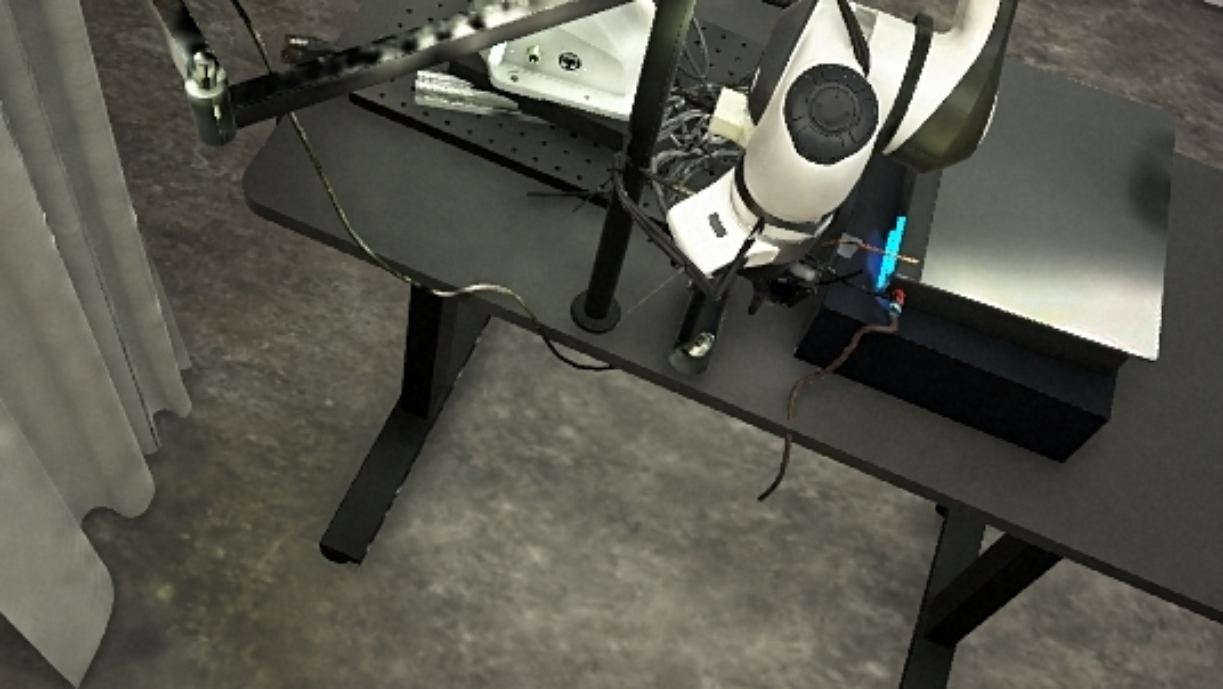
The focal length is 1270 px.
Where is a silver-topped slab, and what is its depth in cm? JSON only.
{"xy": [998, 224], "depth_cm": 125.5}
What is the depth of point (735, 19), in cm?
151.9
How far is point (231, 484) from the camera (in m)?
2.055
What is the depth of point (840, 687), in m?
2.107
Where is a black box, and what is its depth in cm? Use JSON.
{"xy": [1000, 379], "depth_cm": 123.2}
